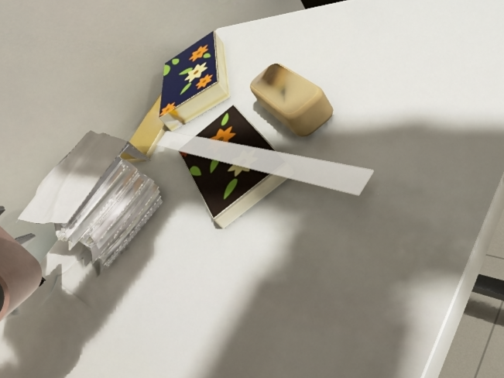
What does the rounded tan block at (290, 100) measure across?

53 millimeters

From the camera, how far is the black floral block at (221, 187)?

439 millimeters

